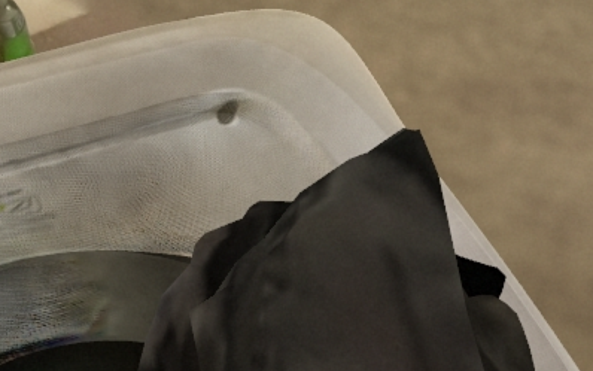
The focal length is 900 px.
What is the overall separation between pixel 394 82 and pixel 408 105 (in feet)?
0.190

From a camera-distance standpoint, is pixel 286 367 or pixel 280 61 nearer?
pixel 286 367

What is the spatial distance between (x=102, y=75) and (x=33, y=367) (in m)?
0.358

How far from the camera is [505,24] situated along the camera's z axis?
1.841m

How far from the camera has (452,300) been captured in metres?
0.169

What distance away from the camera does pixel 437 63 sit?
1777mm

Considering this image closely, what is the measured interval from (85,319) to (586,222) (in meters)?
1.144

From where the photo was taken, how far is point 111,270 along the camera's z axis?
607 millimetres

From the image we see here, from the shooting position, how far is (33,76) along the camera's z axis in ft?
1.739

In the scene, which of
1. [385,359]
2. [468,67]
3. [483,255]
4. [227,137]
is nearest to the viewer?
[385,359]

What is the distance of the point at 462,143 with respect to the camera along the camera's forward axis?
1678 mm

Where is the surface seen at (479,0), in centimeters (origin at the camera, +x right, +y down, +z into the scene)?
(36.6, -37.5, 187.2)

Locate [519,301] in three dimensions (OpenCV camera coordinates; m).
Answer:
(0.122, 0.064, 0.516)

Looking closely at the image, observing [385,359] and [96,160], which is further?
[96,160]

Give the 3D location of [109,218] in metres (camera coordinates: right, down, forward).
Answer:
(-0.119, 0.021, 0.564)

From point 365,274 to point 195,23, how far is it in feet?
1.386

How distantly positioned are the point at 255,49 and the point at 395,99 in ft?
3.843

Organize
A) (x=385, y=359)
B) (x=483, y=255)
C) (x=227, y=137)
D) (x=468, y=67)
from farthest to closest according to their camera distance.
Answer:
(x=468, y=67)
(x=227, y=137)
(x=483, y=255)
(x=385, y=359)

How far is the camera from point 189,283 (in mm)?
270

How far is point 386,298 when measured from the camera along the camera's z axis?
6.94 inches

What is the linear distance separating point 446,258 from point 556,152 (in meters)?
1.569

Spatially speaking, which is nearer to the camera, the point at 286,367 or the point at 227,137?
the point at 286,367

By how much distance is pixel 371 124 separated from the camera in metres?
0.566
